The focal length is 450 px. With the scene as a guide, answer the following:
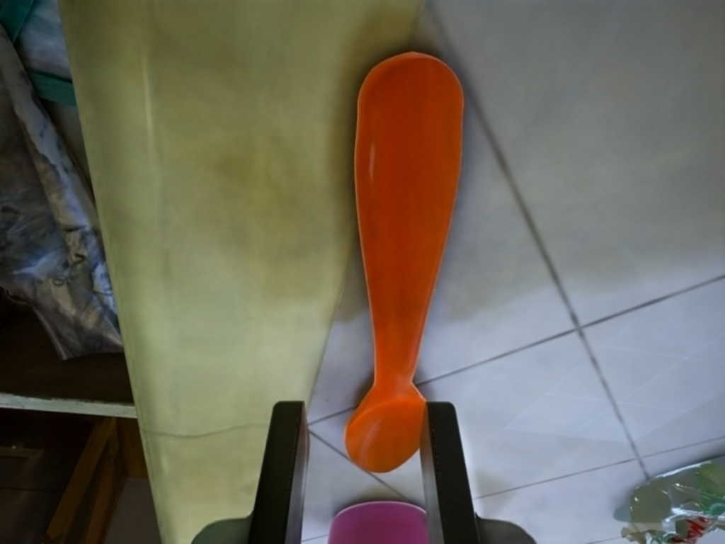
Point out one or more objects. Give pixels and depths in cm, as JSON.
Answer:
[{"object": "orange spoon", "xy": [401, 127], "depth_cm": 8.7}]

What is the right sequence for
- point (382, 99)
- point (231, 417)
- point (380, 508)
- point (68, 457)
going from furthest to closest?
point (68, 457), point (380, 508), point (231, 417), point (382, 99)

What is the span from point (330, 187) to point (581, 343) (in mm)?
100

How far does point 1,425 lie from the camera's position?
152.5 centimetres

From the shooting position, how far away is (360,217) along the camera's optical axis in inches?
4.00

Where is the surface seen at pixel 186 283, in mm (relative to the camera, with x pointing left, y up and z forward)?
(44, -3, 113)

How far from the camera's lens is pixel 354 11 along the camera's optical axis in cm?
7.9

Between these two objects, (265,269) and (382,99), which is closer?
(382,99)

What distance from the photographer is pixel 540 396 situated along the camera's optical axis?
0.552 feet

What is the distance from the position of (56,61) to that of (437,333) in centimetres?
27.8

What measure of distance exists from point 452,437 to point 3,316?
0.446 meters

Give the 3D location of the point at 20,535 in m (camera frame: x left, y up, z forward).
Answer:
(1.008, -0.775, 1.324)

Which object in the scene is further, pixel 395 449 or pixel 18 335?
pixel 18 335

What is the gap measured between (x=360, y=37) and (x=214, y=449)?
158mm

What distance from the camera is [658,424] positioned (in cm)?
18.4

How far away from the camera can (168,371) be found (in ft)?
0.445

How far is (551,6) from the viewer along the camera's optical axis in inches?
3.21

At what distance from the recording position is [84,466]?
1.499 metres
